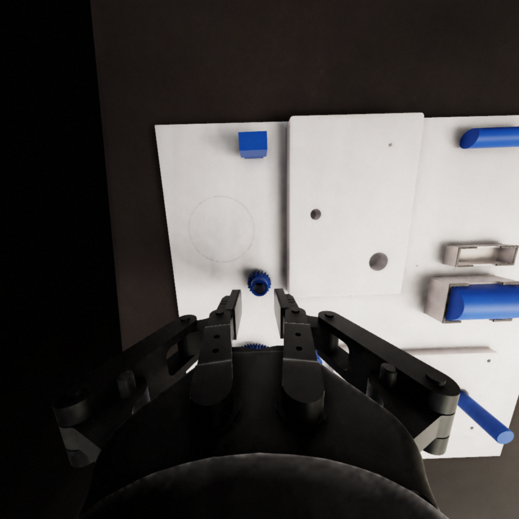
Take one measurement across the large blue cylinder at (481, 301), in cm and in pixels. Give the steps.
Actual size ≈ 3.1 cm
Edge pixels: (481, 283), (482, 319)
Apparent size = sqrt((482 - 481)^2 + (319 - 283)^2) = 36 px
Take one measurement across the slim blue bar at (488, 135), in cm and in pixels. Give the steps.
Actual size ≈ 1.6 cm
Edge pixels: (488, 127), (489, 147)
Apparent size = sqrt((489 - 488)^2 + (147 - 127)^2) = 20 px
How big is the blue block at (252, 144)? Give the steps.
Actual size ≈ 2.1 cm
Edge pixels: (239, 145), (267, 144)
Apparent size = sqrt((267 - 239)^2 + (145 - 144)^2) = 28 px
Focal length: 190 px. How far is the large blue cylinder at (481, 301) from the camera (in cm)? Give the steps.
Depth = focal length * actual size / apparent size = 190 * 3.1 / 36 = 16.4 cm
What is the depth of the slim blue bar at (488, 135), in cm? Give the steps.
Depth = focal length * actual size / apparent size = 190 * 1.6 / 20 = 15.2 cm
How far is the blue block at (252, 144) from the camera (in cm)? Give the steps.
Depth = focal length * actual size / apparent size = 190 * 2.1 / 28 = 14.2 cm
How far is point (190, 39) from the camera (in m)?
0.151
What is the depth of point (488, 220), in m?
0.177
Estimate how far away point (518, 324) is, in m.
0.200
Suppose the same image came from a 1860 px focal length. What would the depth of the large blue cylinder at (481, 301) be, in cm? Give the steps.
Depth = focal length * actual size / apparent size = 1860 * 3.1 / 36 = 160.2 cm
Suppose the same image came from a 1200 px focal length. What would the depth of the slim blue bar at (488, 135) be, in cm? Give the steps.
Depth = focal length * actual size / apparent size = 1200 * 1.6 / 20 = 96.0 cm
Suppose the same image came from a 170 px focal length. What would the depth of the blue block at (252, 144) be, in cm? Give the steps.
Depth = focal length * actual size / apparent size = 170 * 2.1 / 28 = 12.8 cm
